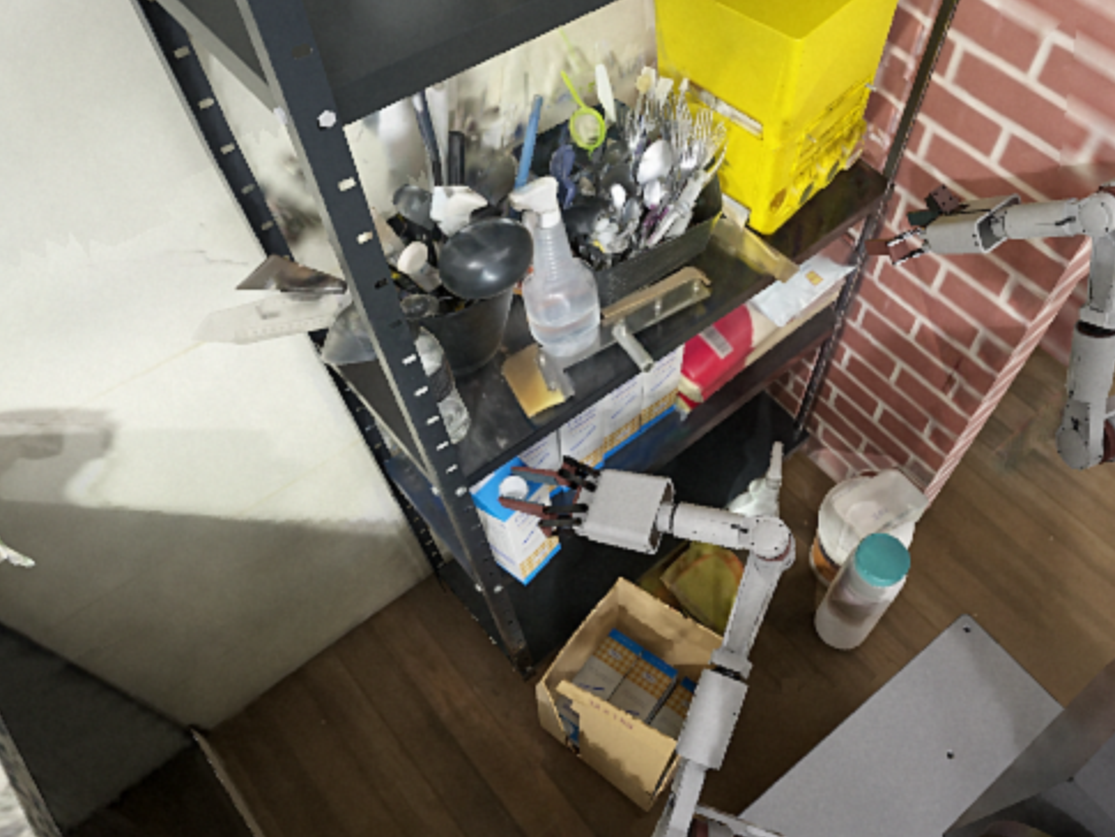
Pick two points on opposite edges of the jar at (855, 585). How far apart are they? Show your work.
Physical span ≈ 10.3 cm
Edges: (837, 575), (888, 606)
Span in pixels = √((888 - 837)² + (606 - 575)²) = 60 px
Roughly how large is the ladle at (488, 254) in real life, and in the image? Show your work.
Physical span ≈ 9.3 cm
Edges: (451, 291), (520, 223)
Span in pixels = √((520 - 451)² + (291 - 223)²) = 97 px
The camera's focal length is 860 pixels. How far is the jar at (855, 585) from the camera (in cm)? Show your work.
Depth = focal length × physical span / span in pixels = 860 × 10.3 / 60 = 147.6 cm
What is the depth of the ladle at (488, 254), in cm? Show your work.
Depth = focal length × physical span / span in pixels = 860 × 9.3 / 97 = 82.5 cm
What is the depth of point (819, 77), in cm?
100.6
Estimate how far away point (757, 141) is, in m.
1.057
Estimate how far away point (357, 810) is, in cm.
150.8
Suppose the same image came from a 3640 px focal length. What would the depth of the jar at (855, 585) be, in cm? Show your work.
Depth = focal length × physical span / span in pixels = 3640 × 10.3 / 60 = 624.9 cm
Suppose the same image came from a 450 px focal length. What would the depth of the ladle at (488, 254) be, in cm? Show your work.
Depth = focal length × physical span / span in pixels = 450 × 9.3 / 97 = 43.1 cm
